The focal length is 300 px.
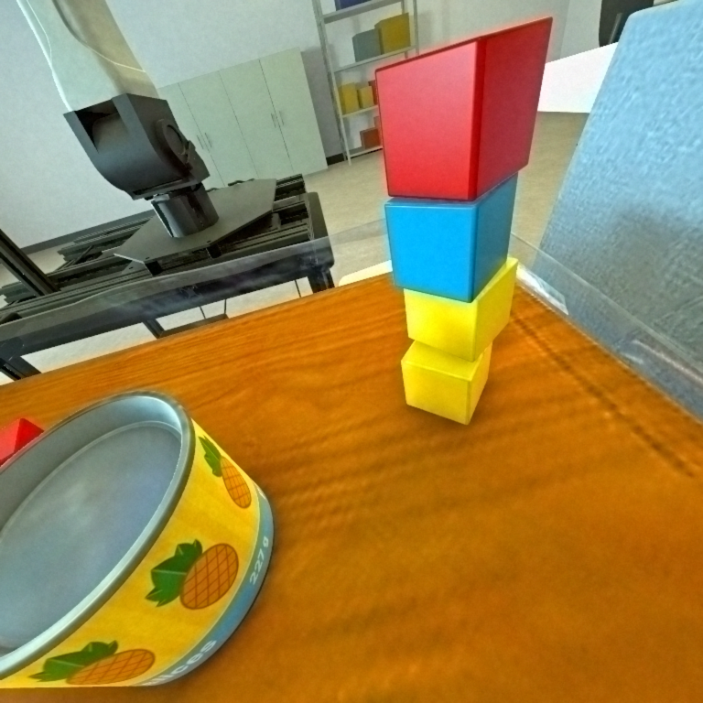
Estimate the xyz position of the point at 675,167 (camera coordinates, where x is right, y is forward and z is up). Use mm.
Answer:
(252, 234, 143)

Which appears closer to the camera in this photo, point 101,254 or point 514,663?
point 514,663

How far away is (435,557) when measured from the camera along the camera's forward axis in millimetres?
96

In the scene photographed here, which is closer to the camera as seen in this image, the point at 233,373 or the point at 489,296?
the point at 489,296

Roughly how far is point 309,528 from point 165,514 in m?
0.060

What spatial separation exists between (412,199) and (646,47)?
339mm

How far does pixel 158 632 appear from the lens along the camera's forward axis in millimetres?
71

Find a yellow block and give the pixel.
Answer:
(482, 319)

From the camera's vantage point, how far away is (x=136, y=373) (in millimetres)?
212

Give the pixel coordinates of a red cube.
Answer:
[459, 95]

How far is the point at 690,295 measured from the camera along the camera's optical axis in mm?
229

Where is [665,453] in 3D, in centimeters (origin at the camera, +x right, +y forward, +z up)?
(10.9, 10.4, -3.5)

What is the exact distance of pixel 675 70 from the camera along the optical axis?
22.8cm

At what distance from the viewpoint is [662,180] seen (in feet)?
0.797

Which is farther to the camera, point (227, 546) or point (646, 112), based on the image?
point (646, 112)

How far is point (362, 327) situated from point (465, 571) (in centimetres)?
13.5

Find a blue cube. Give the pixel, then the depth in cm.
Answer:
[448, 231], 8.2 cm

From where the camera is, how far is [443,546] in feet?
0.322

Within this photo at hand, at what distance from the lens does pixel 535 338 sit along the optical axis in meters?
0.155

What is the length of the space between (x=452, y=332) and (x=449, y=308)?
0.036ft
